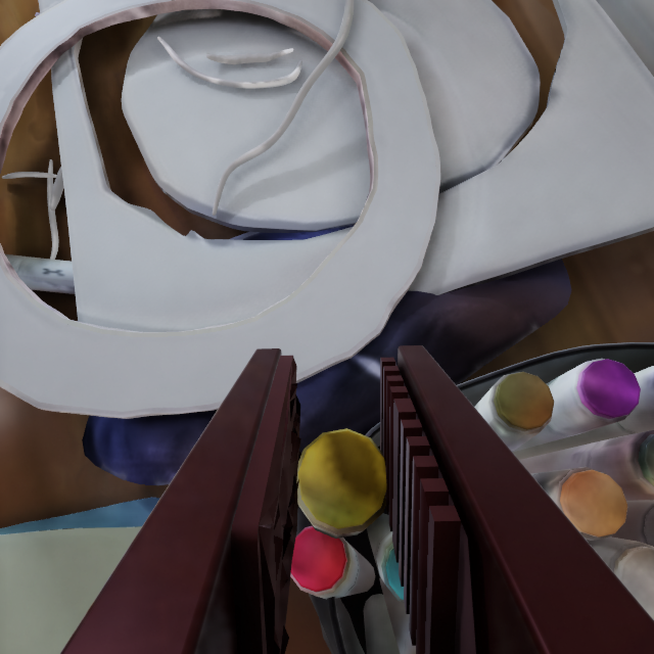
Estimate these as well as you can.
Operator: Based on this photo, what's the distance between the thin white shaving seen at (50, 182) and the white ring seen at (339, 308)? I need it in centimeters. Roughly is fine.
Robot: 19 centimeters
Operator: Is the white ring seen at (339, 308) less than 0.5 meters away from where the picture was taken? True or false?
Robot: True
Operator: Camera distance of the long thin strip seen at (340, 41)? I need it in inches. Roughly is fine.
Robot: 10 inches
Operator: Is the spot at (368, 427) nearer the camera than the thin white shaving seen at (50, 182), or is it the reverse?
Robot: The spot at (368, 427)
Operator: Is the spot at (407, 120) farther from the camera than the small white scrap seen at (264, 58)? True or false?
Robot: False
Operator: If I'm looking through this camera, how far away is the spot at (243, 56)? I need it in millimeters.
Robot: 282 millimeters
